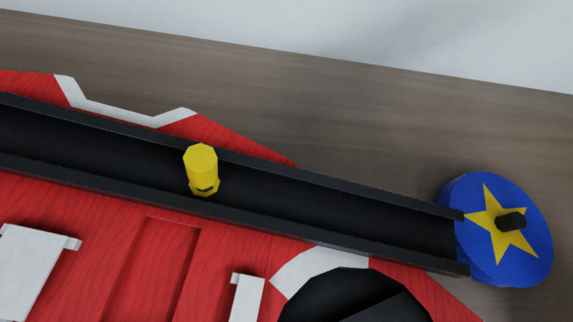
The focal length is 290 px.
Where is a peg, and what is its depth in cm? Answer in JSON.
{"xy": [198, 167], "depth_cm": 14.4}
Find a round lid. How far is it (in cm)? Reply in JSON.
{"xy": [511, 249], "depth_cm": 30.9}
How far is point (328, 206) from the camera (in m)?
0.191
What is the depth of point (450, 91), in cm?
44.3
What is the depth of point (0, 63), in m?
0.310
